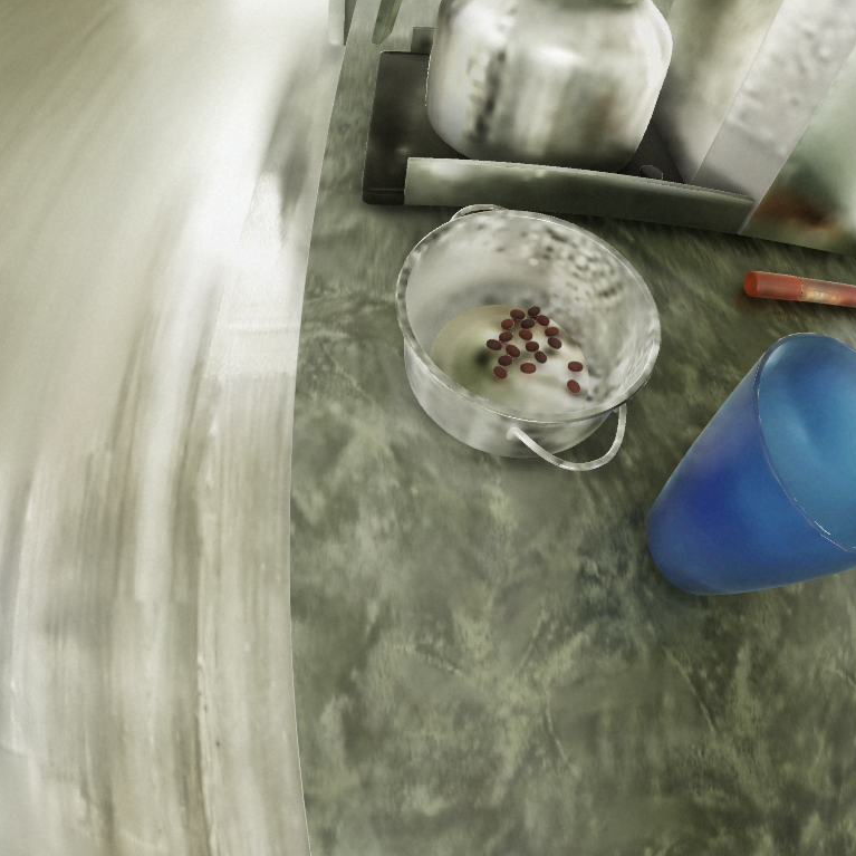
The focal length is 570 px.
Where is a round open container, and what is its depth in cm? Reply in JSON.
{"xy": [527, 414], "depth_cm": 22.0}
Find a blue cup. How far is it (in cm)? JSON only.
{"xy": [839, 459], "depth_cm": 21.9}
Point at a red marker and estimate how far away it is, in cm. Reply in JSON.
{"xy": [819, 291], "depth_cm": 36.4}
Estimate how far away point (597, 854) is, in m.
0.196
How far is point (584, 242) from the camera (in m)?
0.278
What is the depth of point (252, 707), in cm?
86.3
